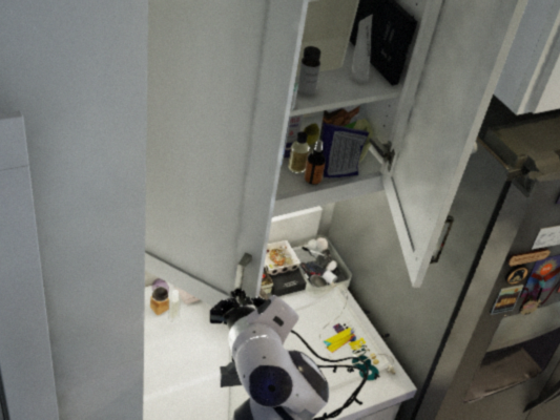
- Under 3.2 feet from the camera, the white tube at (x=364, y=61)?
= no
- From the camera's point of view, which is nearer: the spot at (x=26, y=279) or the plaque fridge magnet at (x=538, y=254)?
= spot at (x=26, y=279)
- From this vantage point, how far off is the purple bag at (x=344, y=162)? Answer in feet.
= 6.5
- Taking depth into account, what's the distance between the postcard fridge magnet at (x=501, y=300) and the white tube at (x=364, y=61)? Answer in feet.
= 2.2
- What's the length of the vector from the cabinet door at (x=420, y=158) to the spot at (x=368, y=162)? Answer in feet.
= 1.1
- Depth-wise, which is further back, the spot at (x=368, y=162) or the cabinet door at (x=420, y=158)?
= spot at (x=368, y=162)
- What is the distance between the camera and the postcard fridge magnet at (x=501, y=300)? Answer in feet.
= 6.0
